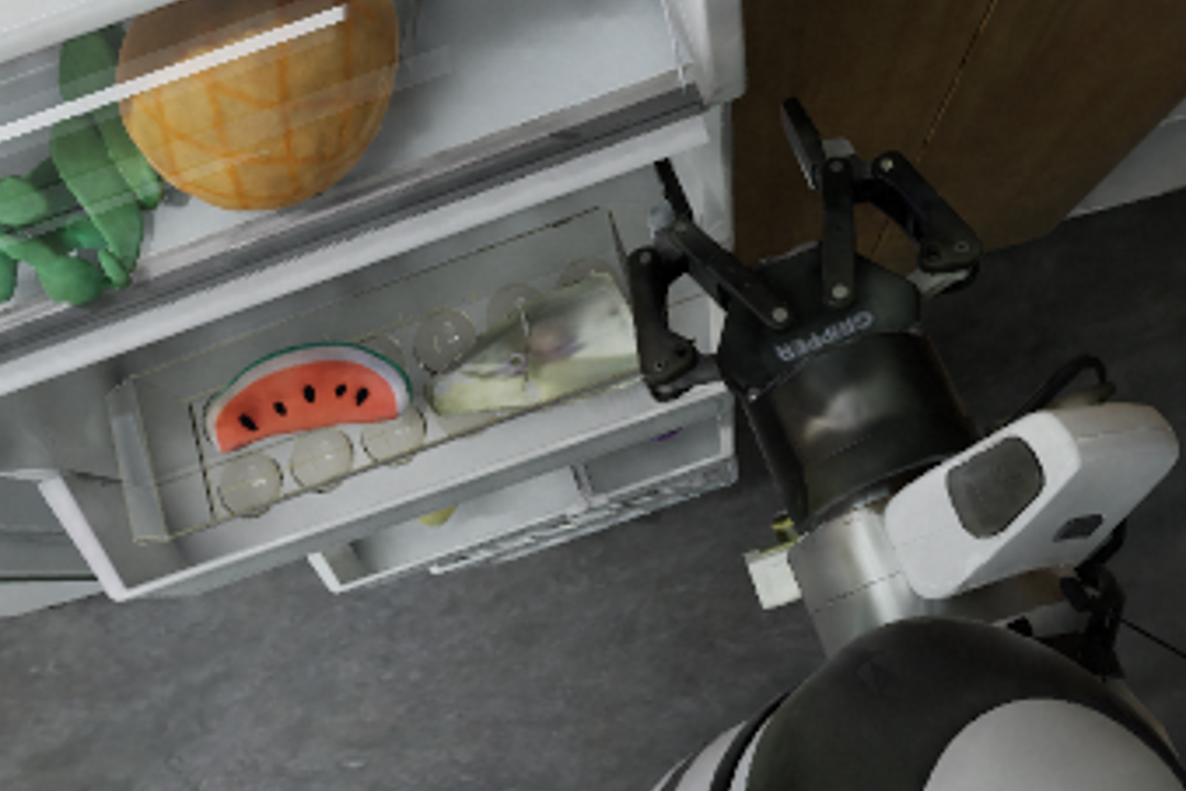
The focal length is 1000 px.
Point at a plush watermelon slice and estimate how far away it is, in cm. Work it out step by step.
Position in the image: (253, 414)
Endpoints: (209, 409), (403, 371)
Span in the image = √((403 - 209)² + (409 - 371)²) = 198 px
Real span ≈ 12.7 cm
Distance = focal length × real span / span in the image = 1000 × 12.7 / 198 = 64.1 cm
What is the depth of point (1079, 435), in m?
0.28
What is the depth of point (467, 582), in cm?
184.2
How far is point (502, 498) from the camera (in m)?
0.99
